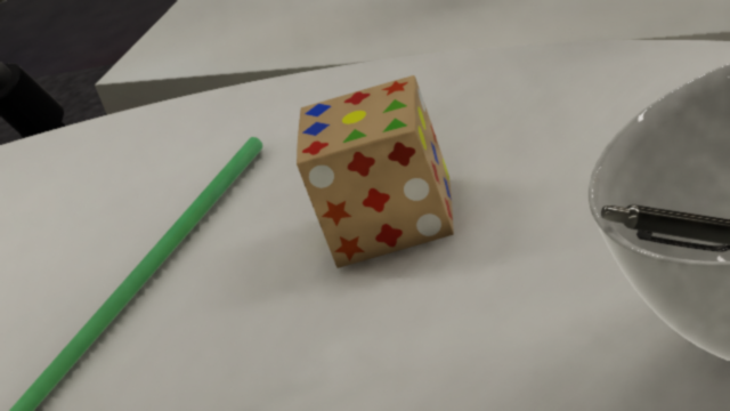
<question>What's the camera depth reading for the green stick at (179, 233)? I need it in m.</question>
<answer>I'd say 1.191 metres.</answer>
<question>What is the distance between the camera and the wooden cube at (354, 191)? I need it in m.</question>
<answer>The wooden cube at (354, 191) sits about 1.107 metres away.</answer>
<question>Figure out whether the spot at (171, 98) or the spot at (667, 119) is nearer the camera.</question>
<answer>I'd say the spot at (667, 119).</answer>
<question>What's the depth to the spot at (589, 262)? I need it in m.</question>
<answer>The camera is 1.061 metres from the spot at (589, 262).</answer>
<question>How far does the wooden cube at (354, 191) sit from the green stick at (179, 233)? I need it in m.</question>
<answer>Best guess: 0.118 metres.</answer>
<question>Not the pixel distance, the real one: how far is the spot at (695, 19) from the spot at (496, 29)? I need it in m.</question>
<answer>That's roughly 0.111 metres.</answer>
